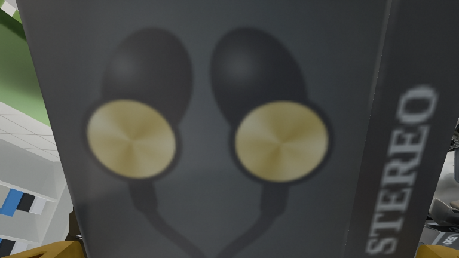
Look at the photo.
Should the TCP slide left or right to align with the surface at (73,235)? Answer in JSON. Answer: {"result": "left"}
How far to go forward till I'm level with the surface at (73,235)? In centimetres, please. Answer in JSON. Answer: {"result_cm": 22.0}
